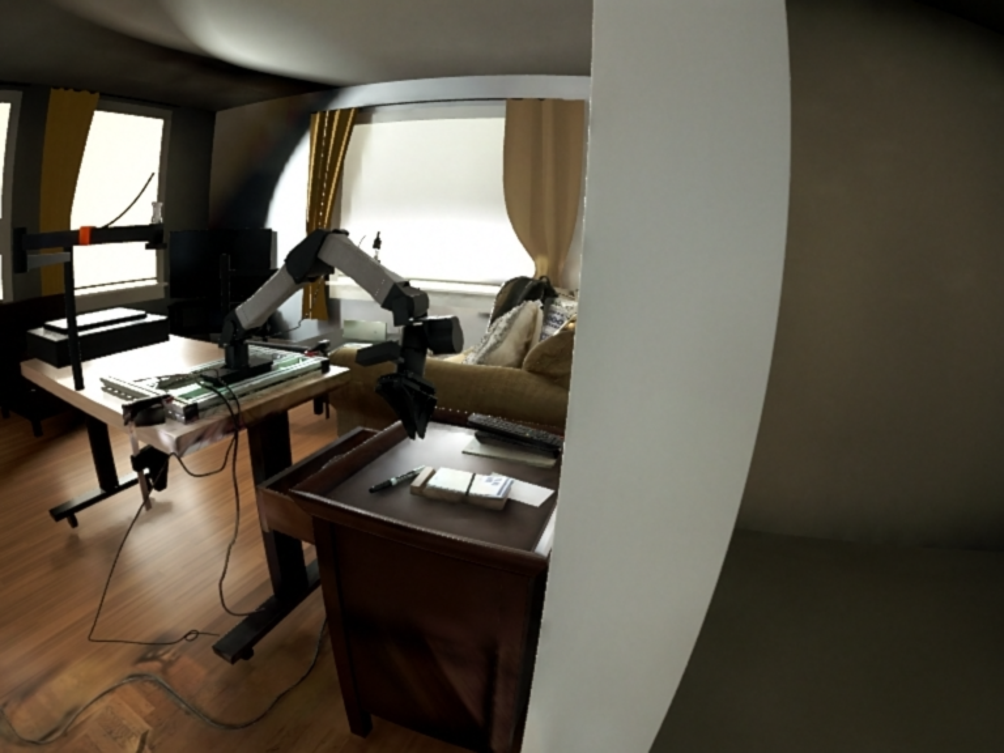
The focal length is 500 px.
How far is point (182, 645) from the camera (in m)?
1.078
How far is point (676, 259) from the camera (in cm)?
32.4
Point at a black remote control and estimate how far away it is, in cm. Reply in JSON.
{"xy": [480, 425], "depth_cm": 102.0}
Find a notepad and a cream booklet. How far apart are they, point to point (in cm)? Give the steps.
Notepad: at (443, 480), depth ~ 83.4 cm
Cream booklet: at (480, 450), depth ~ 101.2 cm
Difference across the image ~ 6.1 cm
Depth difference = 101.2 - 83.4 = 17.8 cm
Straight-line distance = sqrt(difference across the image**2 + depth difference**2) = sqrt(6.1**2 + 17.8**2) = 18.8 cm
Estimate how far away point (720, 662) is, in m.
1.194
